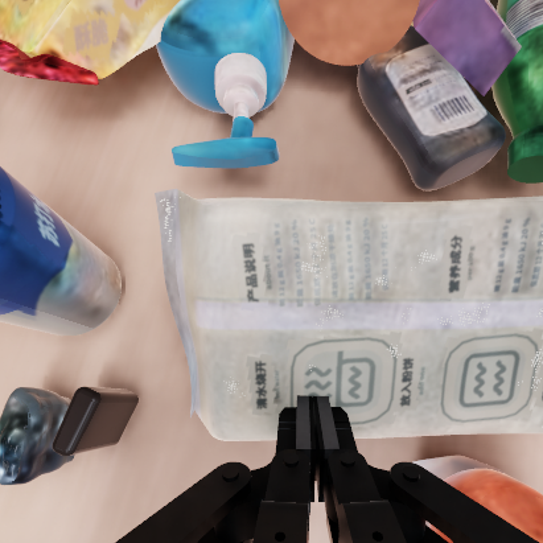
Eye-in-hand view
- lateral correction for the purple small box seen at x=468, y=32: right
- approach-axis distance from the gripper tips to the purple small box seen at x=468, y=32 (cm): 13.1
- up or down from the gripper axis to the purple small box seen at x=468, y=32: up
